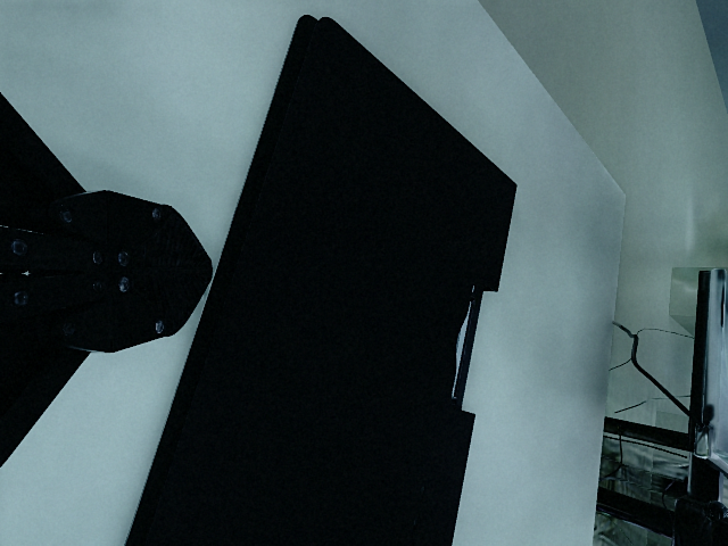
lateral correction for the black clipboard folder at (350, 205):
right
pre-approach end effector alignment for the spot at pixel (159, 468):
1.7 cm to the left and 9.0 cm down
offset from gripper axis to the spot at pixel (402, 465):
10.3 cm to the right and 13.5 cm down
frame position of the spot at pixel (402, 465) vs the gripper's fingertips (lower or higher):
lower
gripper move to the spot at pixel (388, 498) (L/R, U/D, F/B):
9.4 cm to the right, 15.3 cm down and 9.7 cm forward
